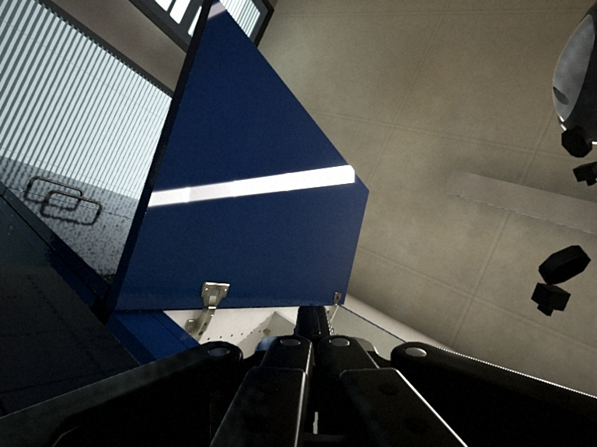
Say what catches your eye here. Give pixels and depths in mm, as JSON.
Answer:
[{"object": "blue cabinet door", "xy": [223, 138], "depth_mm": 458}]

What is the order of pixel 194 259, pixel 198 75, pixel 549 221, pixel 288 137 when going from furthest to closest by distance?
pixel 549 221
pixel 288 137
pixel 194 259
pixel 198 75

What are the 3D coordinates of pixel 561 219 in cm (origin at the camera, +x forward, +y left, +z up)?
(114.7, -101.2, 1.6)

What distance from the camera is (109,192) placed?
1.10 metres

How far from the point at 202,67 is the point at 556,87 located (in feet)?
1.27

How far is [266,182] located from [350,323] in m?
0.67

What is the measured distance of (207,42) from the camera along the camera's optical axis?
407 millimetres

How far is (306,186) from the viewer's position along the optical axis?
70.4 centimetres

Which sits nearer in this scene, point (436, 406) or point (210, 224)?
point (436, 406)

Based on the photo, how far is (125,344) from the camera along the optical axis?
337 millimetres

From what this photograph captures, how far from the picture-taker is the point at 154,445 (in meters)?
0.07

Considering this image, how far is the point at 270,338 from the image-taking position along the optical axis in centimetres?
9.5

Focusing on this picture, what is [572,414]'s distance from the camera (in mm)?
50

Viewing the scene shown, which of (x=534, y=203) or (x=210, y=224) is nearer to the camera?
(x=210, y=224)

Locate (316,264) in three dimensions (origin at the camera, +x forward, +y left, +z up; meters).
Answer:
(0.818, -0.050, -0.112)

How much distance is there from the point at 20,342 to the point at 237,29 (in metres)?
0.66

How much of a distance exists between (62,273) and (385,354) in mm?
879

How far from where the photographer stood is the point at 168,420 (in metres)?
0.07
